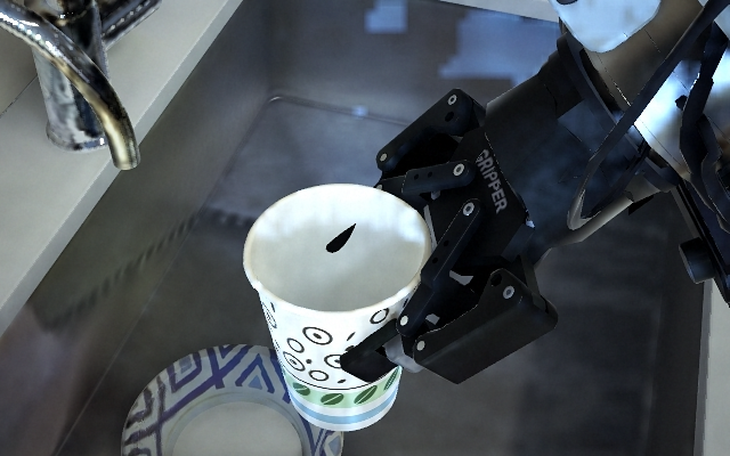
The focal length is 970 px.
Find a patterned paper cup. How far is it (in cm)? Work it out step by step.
Location: (281, 251)
Opposite edges: (297, 411), (353, 184)
Span in pixels = sqrt((353 - 297)^2 + (411 - 184)^2) = 234 px
Real span: about 12.6 cm
Depth = focal length * real span / span in pixels = 970 * 12.6 / 234 = 52.2 cm
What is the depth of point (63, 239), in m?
0.631
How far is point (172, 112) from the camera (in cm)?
76.3
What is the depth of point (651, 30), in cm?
36.6
